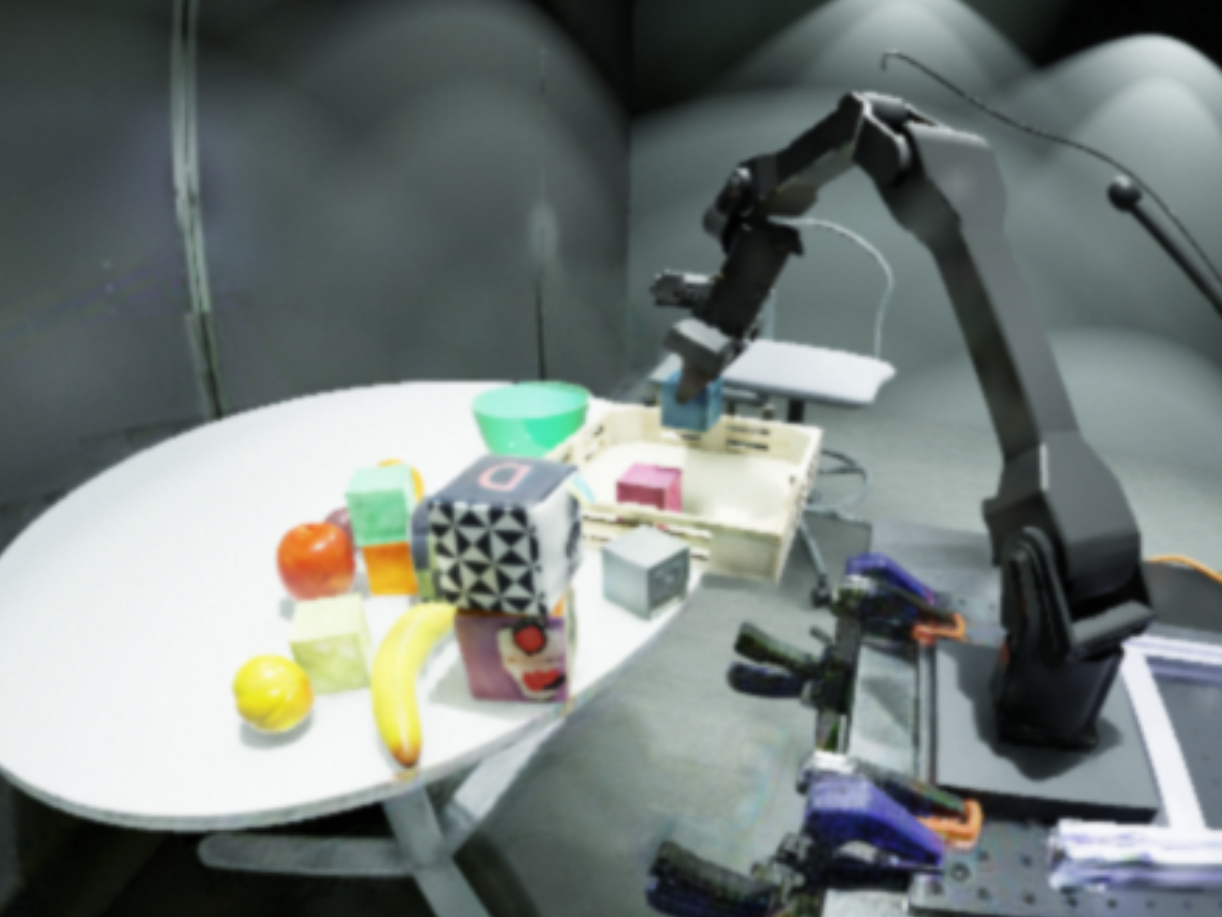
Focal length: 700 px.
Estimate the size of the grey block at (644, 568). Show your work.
Physical size: about 8.6 cm
Edge pixels: (644, 524), (644, 619)
Size in pixels = 619 - 524 = 95 px
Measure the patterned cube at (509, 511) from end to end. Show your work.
Physical size: about 10.8 cm
Edge pixels: (497, 611), (517, 454)
Size in pixels = sqrt((517 - 497)^2 + (611 - 454)^2) = 158 px
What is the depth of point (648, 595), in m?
0.57
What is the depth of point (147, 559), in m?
0.63
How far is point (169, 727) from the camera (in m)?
0.42
